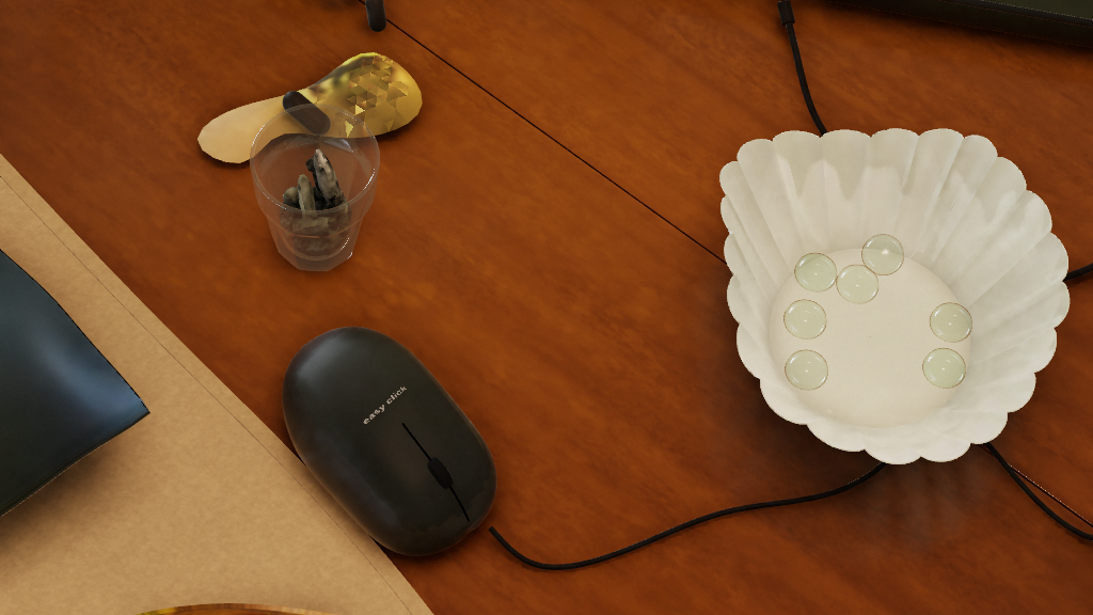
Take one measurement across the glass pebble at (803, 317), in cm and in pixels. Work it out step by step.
Real span ≈ 1.8 cm
Opposite edges: (786, 309), (825, 329)
Span in pixels = √((825 − 786)² + (329 − 309)²) = 44 px
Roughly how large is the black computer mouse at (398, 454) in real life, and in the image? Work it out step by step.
Real span ≈ 10.3 cm
Opposite edges: (305, 344), (466, 535)
Span in pixels = √((466 − 305)² + (535 − 344)²) = 250 px
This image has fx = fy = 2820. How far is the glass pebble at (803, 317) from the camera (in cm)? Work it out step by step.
Distance = focal length × real span ÷ span in pixels = 2820 × 1.8 ÷ 44 = 115.4 cm
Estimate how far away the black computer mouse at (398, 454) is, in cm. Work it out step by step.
Distance = focal length × real span ÷ span in pixels = 2820 × 10.3 ÷ 250 = 116.2 cm
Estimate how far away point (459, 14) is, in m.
1.237
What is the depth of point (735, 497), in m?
1.135
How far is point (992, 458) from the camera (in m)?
1.149
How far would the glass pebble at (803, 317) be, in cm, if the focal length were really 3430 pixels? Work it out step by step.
Distance = focal length × real span ÷ span in pixels = 3430 × 1.8 ÷ 44 = 140.3 cm
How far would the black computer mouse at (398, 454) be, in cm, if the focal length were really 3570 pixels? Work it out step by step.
Distance = focal length × real span ÷ span in pixels = 3570 × 10.3 ÷ 250 = 147.1 cm
